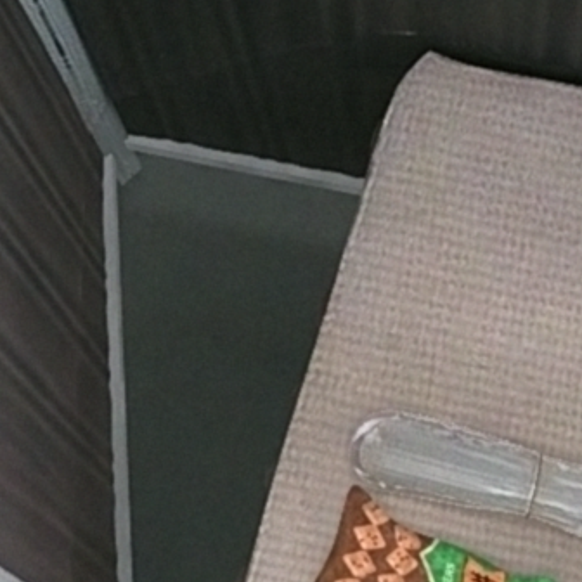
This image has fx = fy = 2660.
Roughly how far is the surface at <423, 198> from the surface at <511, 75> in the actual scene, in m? Around 0.14 metres
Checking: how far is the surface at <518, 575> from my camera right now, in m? Around 2.25 metres
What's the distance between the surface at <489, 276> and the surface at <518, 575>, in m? Around 0.26 metres
